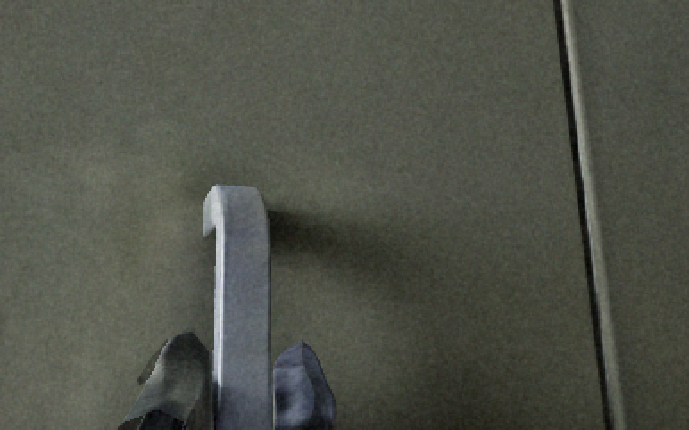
<question>Depth ordering question: the point at (614, 113) in front of the point at (65, 345) relative to the camera?</question>
<answer>no</answer>
<question>From where this photo was taken, how far away is the point at (182, 421) in cm?</question>
<answer>about 9.9 centimeters</answer>
<question>the depth at the point at (293, 332) in cm?</question>
<answer>about 15.1 centimeters</answer>
<question>Report the depth value at the point at (91, 388). Measure in cm.</question>
<answer>about 13.5 centimeters</answer>
<question>Camera distance of the point at (357, 307) in cm?</question>
<answer>about 15.7 centimeters</answer>
<question>how far away is the point at (495, 252) from the camera in this shot
Measure in cm.</question>
<answer>about 17.1 centimeters</answer>
